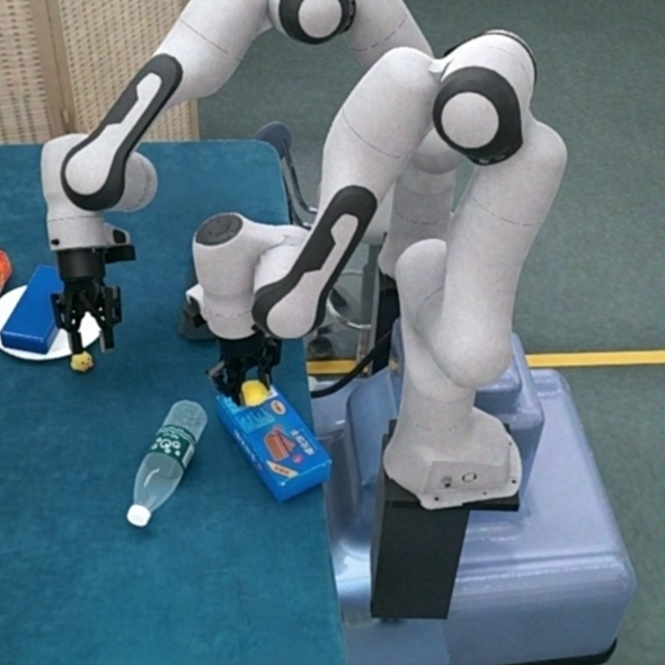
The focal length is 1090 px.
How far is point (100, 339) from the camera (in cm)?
173.5
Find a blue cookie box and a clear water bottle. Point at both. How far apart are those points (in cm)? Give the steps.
Blue cookie box: at (282, 469), depth ≈ 170.3 cm
Clear water bottle: at (186, 428), depth ≈ 173.2 cm
Gap across the image ≈ 16.6 cm
Depth gap = 173.2 − 170.3 = 2.9 cm
Total distance = √(gap across the image² + depth gap²) = √(16.6² + 2.9²) = 16.9 cm
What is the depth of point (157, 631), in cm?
154.5
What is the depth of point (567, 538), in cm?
214.6
